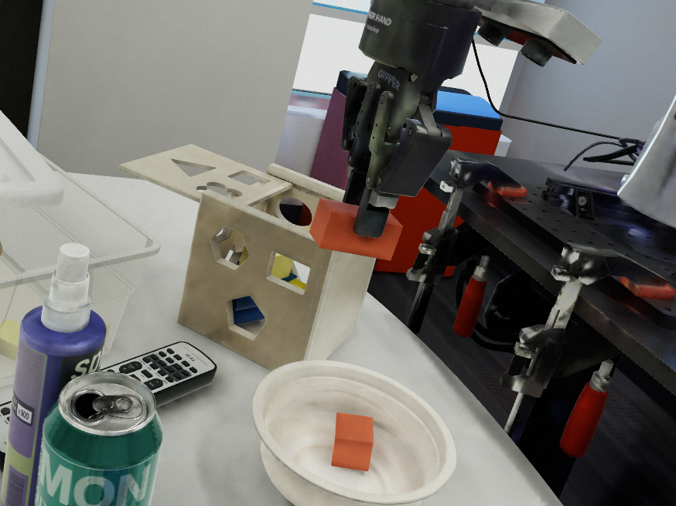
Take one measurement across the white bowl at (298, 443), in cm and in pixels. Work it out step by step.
True size ~ 14.5 cm
Edges: (252, 397), (439, 490)
Size in the image = sqrt((439 - 252)**2 + (490 - 397)**2) = 209 px
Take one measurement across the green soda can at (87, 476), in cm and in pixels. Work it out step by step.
True size ~ 6.5 cm
Edges: (37, 471), (154, 484)
Size in the image = sqrt((154 - 37)**2 + (484 - 471)**2) = 118 px
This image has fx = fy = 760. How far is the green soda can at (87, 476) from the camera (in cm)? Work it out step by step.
Depth = focal length * true size / size in the image = 760 * 6.5 / 118 = 41.9 cm
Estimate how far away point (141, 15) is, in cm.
203.2
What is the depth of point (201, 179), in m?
0.751
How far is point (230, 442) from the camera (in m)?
0.599
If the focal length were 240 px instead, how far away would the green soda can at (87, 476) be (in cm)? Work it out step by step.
Depth = focal length * true size / size in the image = 240 * 6.5 / 118 = 13.2 cm
